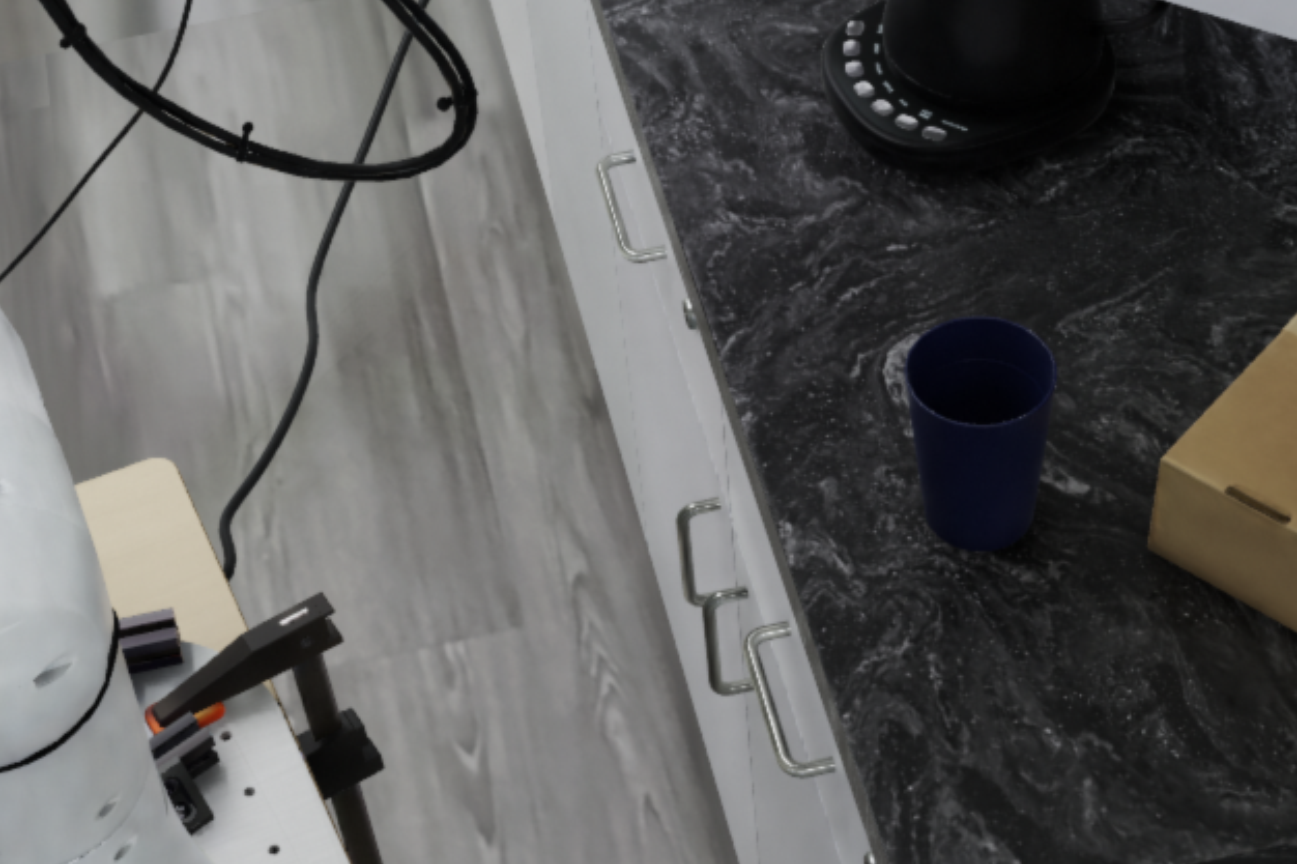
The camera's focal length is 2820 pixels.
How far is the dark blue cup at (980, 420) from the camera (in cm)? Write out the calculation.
Physical size ~ 13.3 cm
Edges: (980, 317), (980, 551)
Apparent size = 551 - 317 = 234 px
Distance = focal length * physical size / apparent size = 2820 * 13.3 / 234 = 160.3 cm
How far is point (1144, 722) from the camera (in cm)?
149.2
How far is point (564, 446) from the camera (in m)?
2.820
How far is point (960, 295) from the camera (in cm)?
173.1
